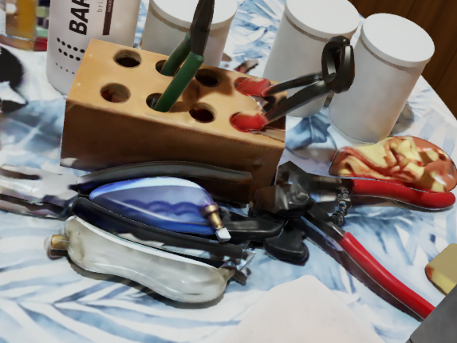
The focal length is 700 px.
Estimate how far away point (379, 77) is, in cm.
65.9
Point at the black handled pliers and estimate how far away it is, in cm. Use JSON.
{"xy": [54, 190], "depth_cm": 53.6}
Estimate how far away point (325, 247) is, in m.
0.598
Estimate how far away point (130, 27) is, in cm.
61.8
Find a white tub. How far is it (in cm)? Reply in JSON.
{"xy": [395, 58], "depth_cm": 64.0}
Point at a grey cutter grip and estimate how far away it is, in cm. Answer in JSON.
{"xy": [169, 272], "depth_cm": 52.1}
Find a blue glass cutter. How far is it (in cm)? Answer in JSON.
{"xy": [161, 202], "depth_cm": 54.7}
